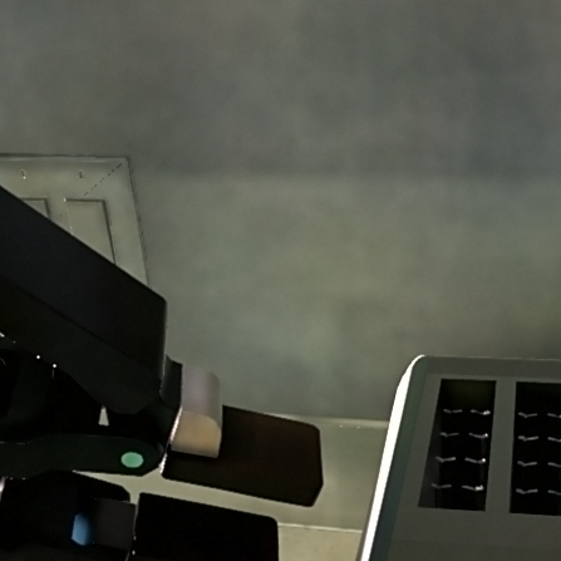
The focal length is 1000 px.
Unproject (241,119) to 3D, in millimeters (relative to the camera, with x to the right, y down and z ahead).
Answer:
(-26, -109, 705)

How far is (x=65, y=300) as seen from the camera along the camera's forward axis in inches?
7.85

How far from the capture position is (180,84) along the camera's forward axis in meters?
0.71

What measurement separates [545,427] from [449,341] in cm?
12.0

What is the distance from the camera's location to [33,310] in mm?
195

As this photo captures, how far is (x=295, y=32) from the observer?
2.197ft

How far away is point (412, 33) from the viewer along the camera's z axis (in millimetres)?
649

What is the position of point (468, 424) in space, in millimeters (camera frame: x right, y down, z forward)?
(123, 94, 643)

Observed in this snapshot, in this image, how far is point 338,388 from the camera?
0.77 m

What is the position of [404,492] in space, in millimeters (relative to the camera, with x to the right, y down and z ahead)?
(66, 113, 525)

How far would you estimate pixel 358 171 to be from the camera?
69.6 cm

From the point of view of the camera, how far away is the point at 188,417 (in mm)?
219

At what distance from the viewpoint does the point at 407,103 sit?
0.67 metres

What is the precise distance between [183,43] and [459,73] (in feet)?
0.61
